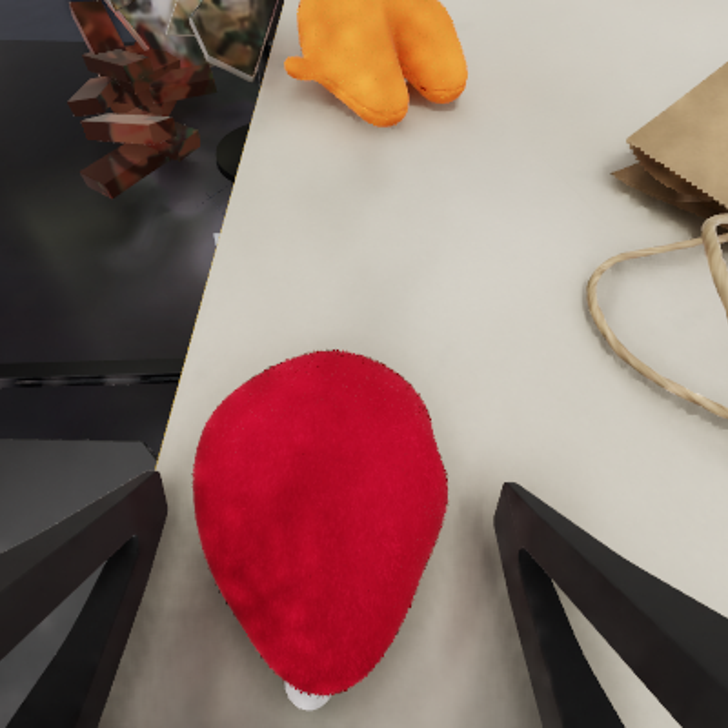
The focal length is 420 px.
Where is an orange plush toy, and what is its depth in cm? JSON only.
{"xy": [381, 55], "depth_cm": 21.8}
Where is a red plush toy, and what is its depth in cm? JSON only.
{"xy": [321, 439], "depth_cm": 8.9}
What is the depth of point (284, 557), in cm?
8.5
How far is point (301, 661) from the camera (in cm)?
8.3
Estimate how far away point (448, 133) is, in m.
0.234
